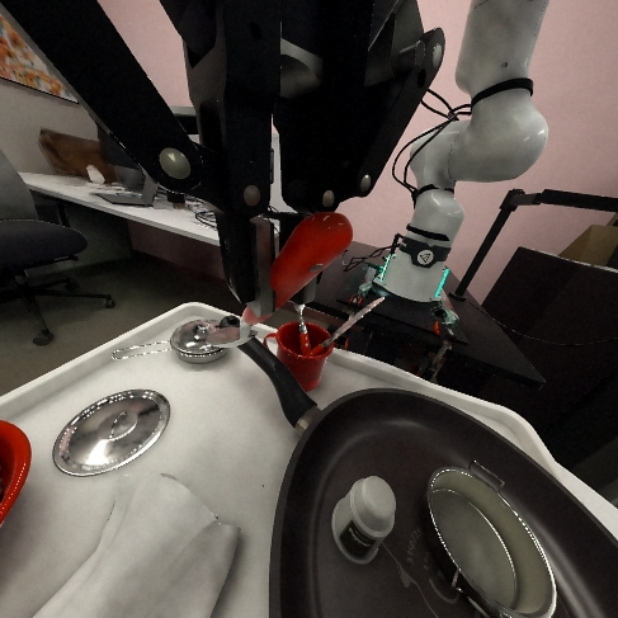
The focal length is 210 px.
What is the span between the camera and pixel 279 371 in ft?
0.901

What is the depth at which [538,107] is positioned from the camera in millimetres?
1015

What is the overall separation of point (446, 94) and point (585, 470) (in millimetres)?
1887

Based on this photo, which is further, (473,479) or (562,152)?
(562,152)

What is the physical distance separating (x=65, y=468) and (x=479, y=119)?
75.1 cm

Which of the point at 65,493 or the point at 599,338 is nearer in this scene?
the point at 65,493

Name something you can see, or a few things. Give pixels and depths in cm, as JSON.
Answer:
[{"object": "office chair", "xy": [26, 244], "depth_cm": 107.9}, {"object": "steel pot", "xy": [501, 547], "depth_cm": 21.4}, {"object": "red-handled utensil", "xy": [310, 249], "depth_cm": 5.7}, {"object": "shaker", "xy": [358, 515], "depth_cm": 17.5}]

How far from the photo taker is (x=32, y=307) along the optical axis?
4.032 feet

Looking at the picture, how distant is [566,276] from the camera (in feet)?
2.576

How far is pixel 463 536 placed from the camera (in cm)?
21.7

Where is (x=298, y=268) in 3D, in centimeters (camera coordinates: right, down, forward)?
(-0.3, -1.3, 6.6)

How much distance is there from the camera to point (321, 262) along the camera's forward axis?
0.065m

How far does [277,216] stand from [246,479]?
2.591ft

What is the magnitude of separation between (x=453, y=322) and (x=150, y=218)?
138.5 cm

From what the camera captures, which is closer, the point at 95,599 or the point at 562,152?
the point at 95,599

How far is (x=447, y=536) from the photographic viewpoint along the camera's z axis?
0.703 ft

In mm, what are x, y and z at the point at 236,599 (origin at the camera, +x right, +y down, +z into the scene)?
(-54, 219, 166)

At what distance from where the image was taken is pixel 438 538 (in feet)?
0.633
